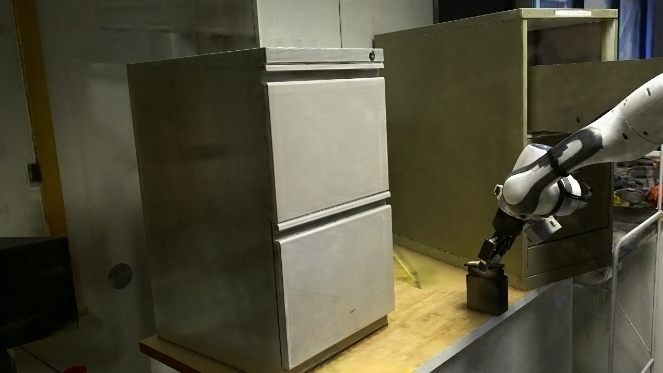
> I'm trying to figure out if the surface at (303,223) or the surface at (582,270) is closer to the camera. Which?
The surface at (303,223).
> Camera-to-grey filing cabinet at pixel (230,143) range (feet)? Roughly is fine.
Approximately 4 feet.
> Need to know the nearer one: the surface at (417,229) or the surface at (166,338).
The surface at (166,338).
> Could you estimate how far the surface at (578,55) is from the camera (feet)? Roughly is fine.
Approximately 6 feet.
